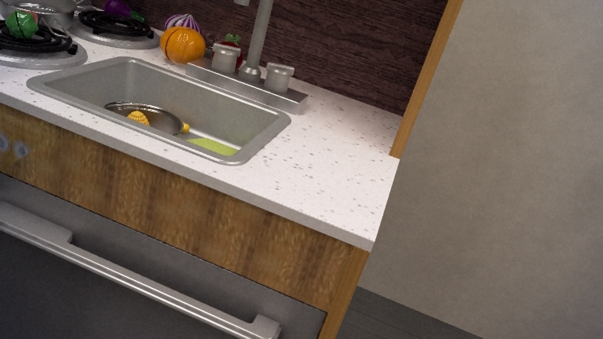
Depth of the spot at pixel (166, 66) from the viewer? No need to be exact. Spell it out.
=> sixty-eight centimetres
Which one is more in the foreground, the spot at pixel (317, 267) or the tap spout near (250, 73)?
=> the spot at pixel (317, 267)
How do the spot at pixel (422, 328) and the tap knob near (224, 65) compare, which is closer to the camera?
=> the tap knob near (224, 65)
